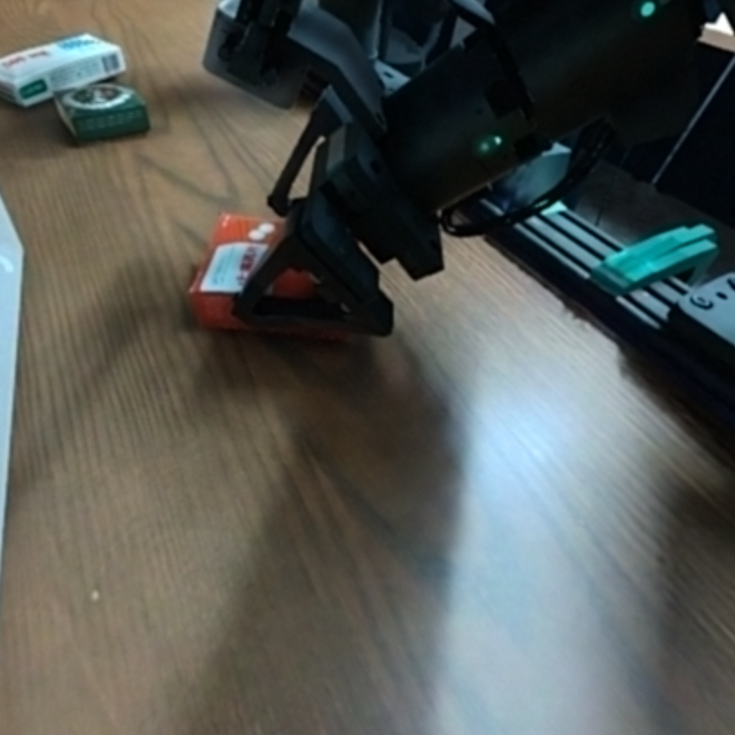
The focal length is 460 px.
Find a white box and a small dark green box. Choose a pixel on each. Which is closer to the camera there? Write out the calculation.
White box: at (80, 53), depth ≈ 45.5 cm
Small dark green box: at (124, 104), depth ≈ 39.1 cm
Comparison: 39.1 < 45.5
Closer to the camera: small dark green box
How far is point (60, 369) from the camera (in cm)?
23.2
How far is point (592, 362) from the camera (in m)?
0.266
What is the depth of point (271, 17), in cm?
15.8
